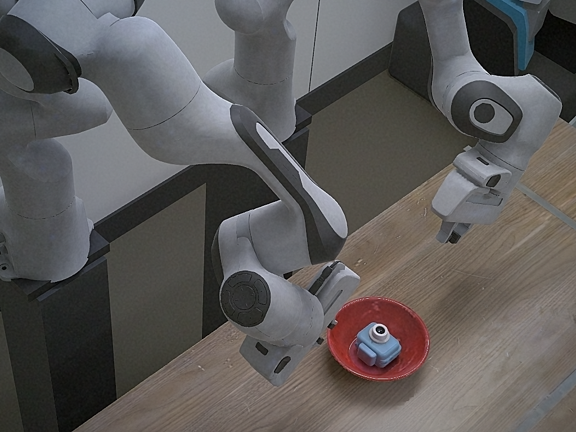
1. For the log: distance between the surface at (503,215) and the surface at (306,116) (metres)?
0.42 meters
2. Compute the depth of the surface at (188,190) in camera coordinates. Answer in metres.
3.21 meters
3. What's the depth to the surface at (306,116) (metres)?
2.17 meters
4. Which one's further back, the surface at (468,146) or the surface at (54,87)?
the surface at (468,146)
5. What distance separates the surface at (503,215) from the camera (metres)?
2.05 meters
